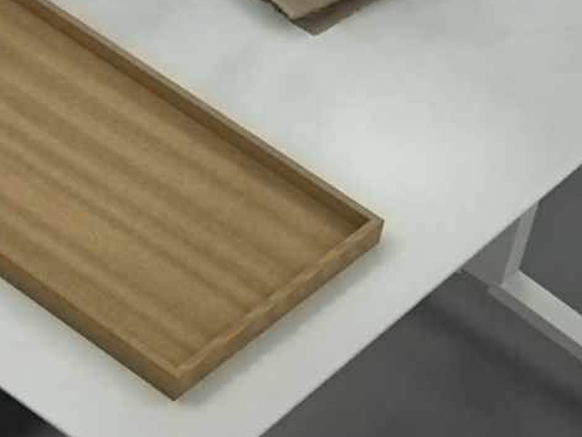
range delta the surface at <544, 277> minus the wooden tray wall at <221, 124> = 1.15m
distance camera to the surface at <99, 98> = 2.21m
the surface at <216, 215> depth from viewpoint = 2.13m
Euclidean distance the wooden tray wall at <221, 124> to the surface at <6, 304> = 0.27m
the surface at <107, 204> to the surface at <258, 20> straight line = 0.30m
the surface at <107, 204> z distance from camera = 2.12m
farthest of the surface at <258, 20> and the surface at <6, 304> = The surface at <258, 20>
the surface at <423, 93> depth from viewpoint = 2.30m
